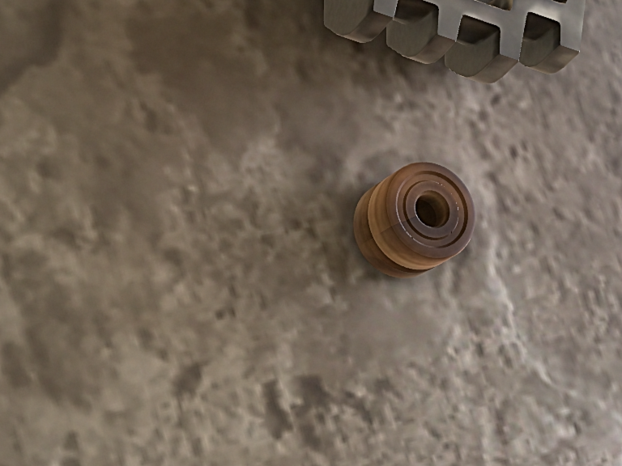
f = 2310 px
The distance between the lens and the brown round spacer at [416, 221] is 29 in.
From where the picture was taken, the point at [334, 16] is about 30 in away.
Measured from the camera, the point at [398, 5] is 29 in away.
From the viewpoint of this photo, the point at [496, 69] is 30 in away.
